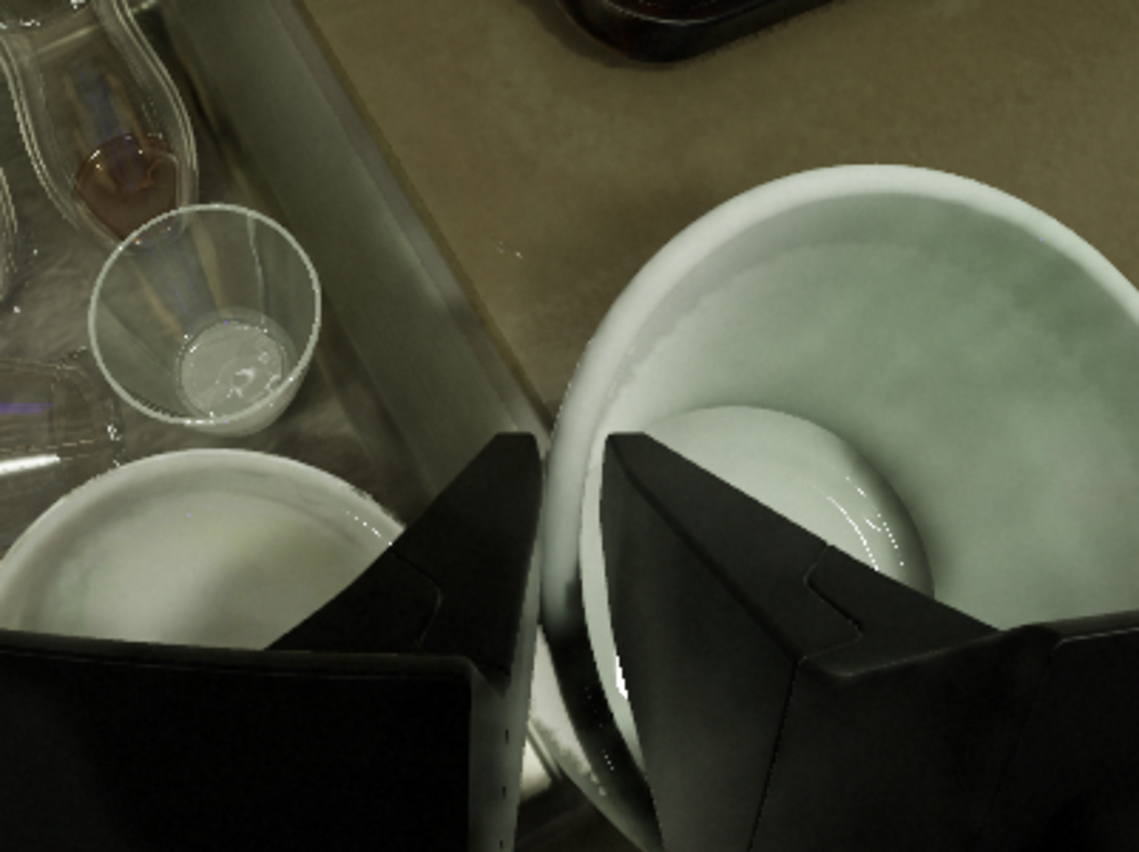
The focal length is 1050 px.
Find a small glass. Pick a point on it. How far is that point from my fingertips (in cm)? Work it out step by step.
Where the fingertips would meet: pixel (558, 481), depth ≈ 10.9 cm
Small glass: pixel (203, 276), depth ≈ 37.1 cm
Ahead = object depth − fingertip depth = 37.1 − 10.9 = 26.2 cm
Right of the fingertips ≈ -10.2 cm
Down from the fingertips ≈ -2.5 cm
Total distance = √(ahead² + right² + down²) = √(26.2² + (-10.2)² + (-2.5)²) = 28.2 cm
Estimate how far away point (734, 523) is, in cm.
7.9
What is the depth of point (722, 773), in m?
0.067
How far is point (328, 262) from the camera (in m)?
0.376
